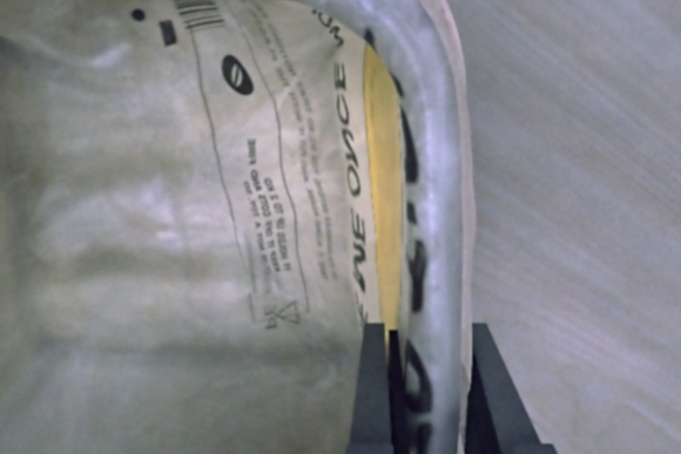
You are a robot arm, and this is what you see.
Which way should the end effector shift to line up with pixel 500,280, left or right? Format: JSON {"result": "right"}
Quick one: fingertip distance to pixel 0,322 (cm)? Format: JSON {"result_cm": 16.2}
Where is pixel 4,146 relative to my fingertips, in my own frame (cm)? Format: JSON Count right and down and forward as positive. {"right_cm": -13.0, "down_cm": -1.7, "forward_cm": 10.8}
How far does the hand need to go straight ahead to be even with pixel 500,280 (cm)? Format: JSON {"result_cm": 14.1}
